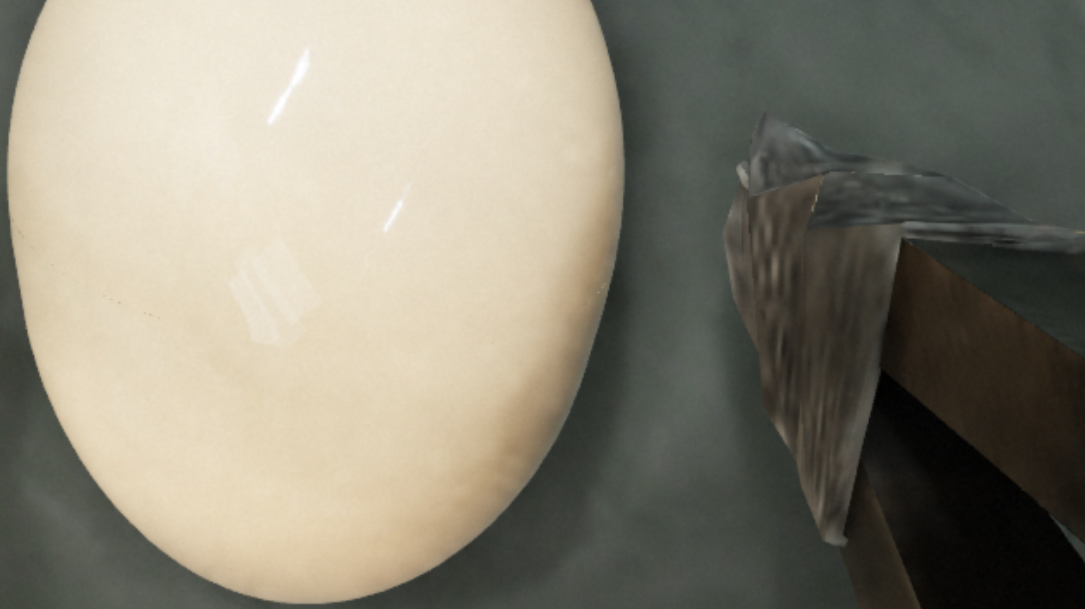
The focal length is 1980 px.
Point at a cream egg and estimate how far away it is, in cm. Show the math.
Pixel: (354, 144)
Endpoints: (32, 31), (612, 70)
Size in the image = √((612 − 32)² + (70 − 31)²) = 581 px
Physical size ≈ 3.9 cm
Distance from the camera = focal length × physical size ÷ size in the image = 1980 × 3.9 ÷ 581 = 13.3 cm
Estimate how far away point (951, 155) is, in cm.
17.3
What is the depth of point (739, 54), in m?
0.17
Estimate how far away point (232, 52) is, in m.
0.12
